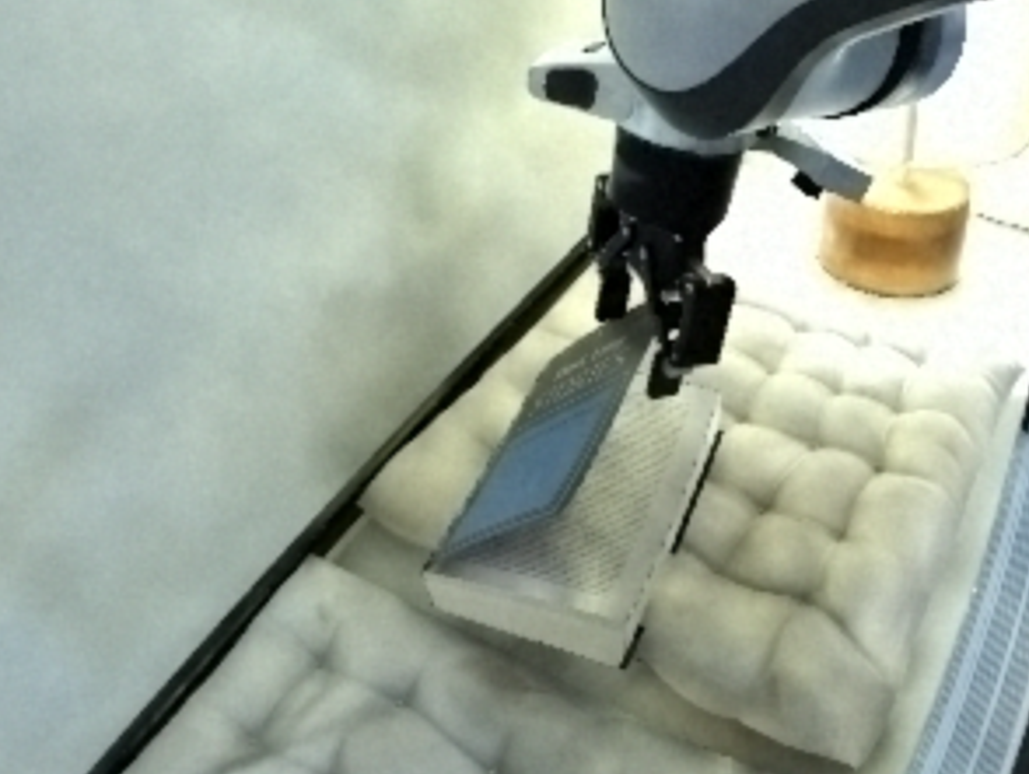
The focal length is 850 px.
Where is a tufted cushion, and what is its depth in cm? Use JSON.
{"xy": [866, 495], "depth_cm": 57.8}
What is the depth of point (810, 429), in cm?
63.1
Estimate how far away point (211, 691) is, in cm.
55.5
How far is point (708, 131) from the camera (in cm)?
29.6
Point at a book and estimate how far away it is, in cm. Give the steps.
Position in the image: (558, 527)
Endpoints: (500, 439), (688, 520)
Apparent size = sqrt((688 - 500)^2 + (520 - 439)^2) = 205 px
Physical size: about 14.6 cm
Distance = focal length * physical size / apparent size = 850 * 14.6 / 205 = 60.5 cm
